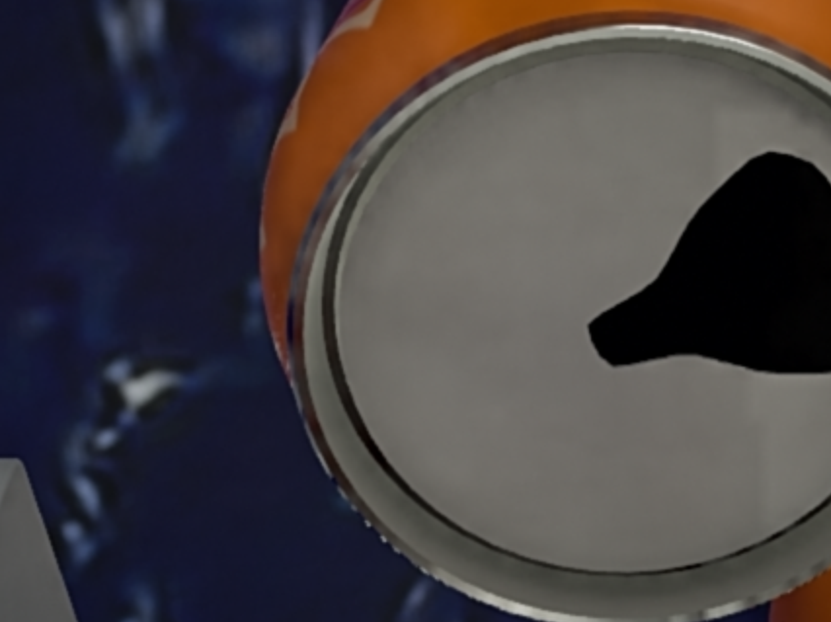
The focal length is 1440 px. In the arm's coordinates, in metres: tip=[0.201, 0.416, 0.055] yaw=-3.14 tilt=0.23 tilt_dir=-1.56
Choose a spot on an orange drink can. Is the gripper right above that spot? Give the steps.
Orange drink can: pixel (652, 190)
Where the gripper would land: (601, 427)
Error right in the picture ≈ 0.004 m
Error up in the picture ≈ 0.021 m
Picture right, in the arm's axes = (cos(yaw), sin(yaw)) = (cos(-3.14), sin(-3.14)) = (-1.000, -0.002)
Picture up, in the arm's axes = (-sin(yaw), cos(yaw)) = (0.002, -1.000)
Move = error right × picture right + error up × picture up = 0.004 × (-1.000, -0.002) + 0.021 × (0.002, -1.000) = (-0.004, -0.021) m
Target = tip + move = (0.201, 0.416) + (-0.004, -0.021) = (0.197, 0.395) m
Distance to move = √((-0.004)² + (-0.021)²) = 0.021 m
Lined up (within 0.02 m)? 0.021 ≥ 0.02, so no
